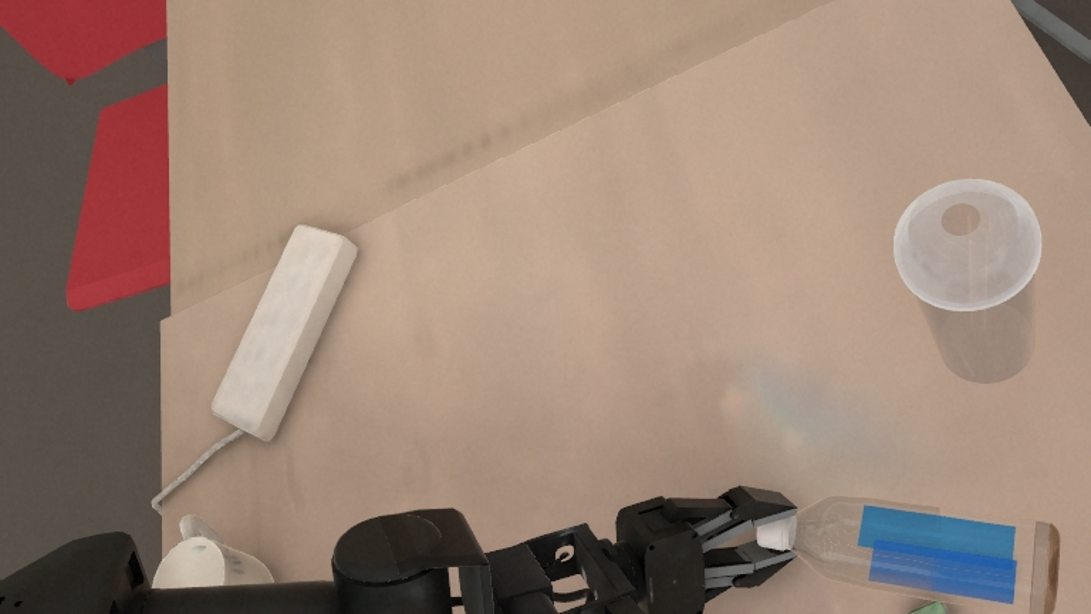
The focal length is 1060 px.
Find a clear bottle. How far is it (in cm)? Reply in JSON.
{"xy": [953, 567], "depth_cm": 74.2}
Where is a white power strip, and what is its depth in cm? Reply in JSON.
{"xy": [264, 392], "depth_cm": 113.5}
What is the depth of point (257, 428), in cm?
111.9
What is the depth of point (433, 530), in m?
0.734
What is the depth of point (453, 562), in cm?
70.6
